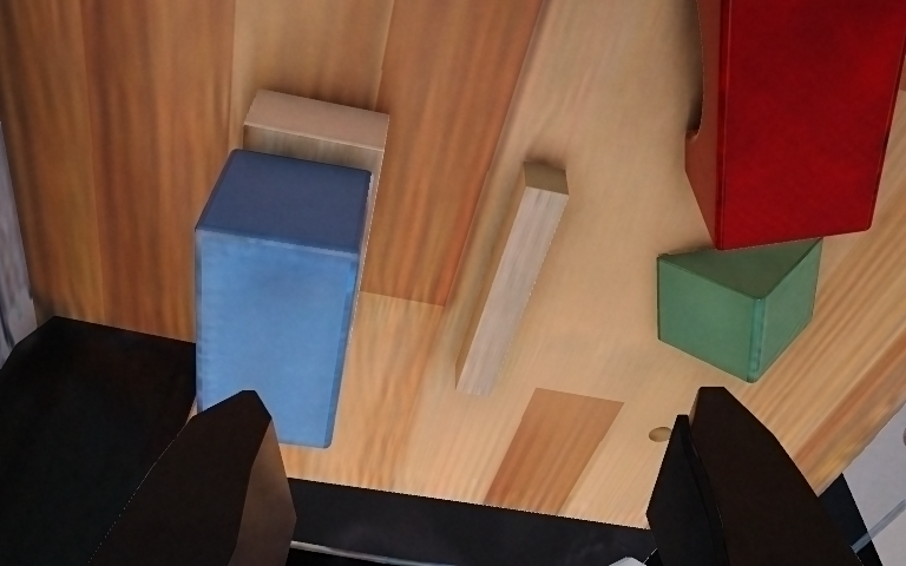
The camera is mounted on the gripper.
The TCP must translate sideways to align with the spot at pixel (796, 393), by 98 millimeters to the right.
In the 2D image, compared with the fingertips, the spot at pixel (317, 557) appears lower.
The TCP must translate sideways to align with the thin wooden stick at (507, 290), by 11 millimeters to the right.
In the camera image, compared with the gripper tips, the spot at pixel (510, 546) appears lower.
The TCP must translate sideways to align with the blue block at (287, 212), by 33 millimeters to the left.
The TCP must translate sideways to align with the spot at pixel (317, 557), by 70 millimeters to the left.
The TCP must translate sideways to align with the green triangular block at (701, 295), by 58 millimeters to the right.
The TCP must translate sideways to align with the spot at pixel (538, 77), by 15 millimeters to the right.
